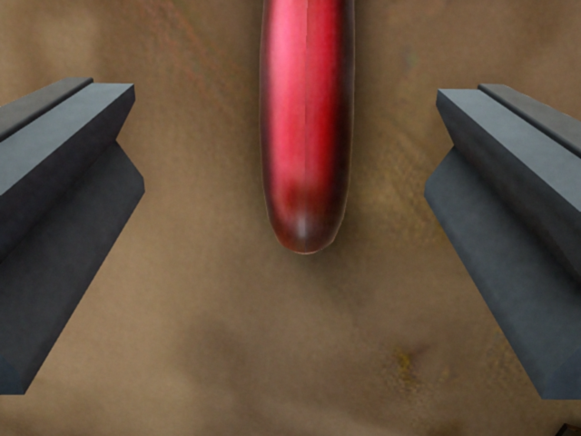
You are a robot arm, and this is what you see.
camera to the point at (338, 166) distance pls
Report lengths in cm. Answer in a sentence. The point at (338, 166) lies at roughly 11.7 centimeters from the camera.
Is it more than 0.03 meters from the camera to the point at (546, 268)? yep
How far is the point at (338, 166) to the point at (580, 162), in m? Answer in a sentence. Measured point to point, the point at (338, 166) and the point at (580, 162) are 0.058 meters apart.
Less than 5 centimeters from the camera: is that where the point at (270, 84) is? nope
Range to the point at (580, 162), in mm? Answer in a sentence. The depth of the point at (580, 162) is 64 millimeters.
